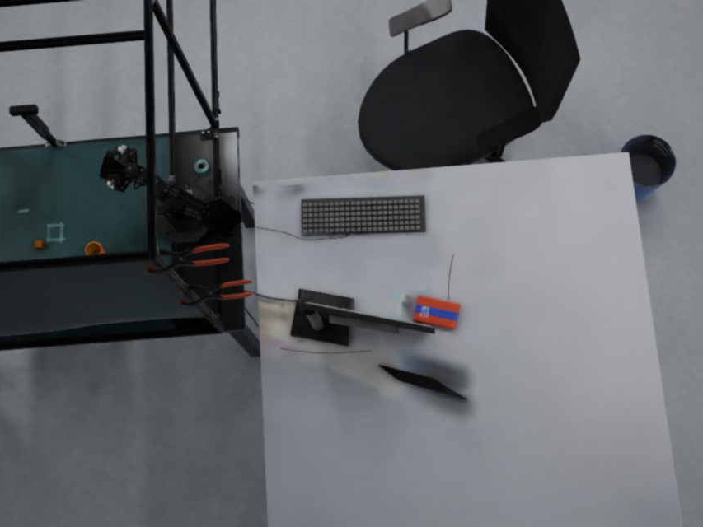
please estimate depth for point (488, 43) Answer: 13.3 ft
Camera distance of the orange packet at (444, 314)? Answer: 11.5 ft
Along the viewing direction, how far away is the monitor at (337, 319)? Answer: 10.6 ft
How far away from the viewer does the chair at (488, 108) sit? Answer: 13.0 ft
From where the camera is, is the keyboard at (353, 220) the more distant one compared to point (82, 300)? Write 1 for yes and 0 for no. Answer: 1
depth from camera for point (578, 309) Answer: 11.5 ft
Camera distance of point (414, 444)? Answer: 11.2 ft
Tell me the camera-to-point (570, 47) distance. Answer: 11.1 ft
